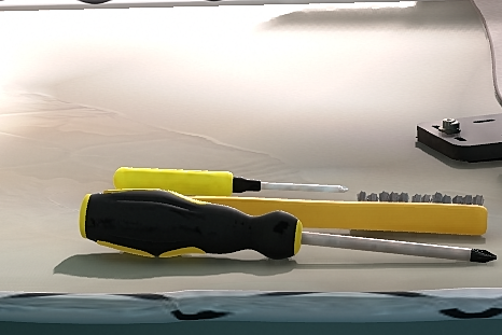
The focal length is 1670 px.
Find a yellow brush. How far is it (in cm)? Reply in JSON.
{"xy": [413, 214], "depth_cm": 87.8}
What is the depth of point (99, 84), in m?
1.248
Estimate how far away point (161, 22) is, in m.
1.456
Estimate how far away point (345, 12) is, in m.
1.467
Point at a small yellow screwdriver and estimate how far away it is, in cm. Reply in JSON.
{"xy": [181, 178], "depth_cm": 96.4}
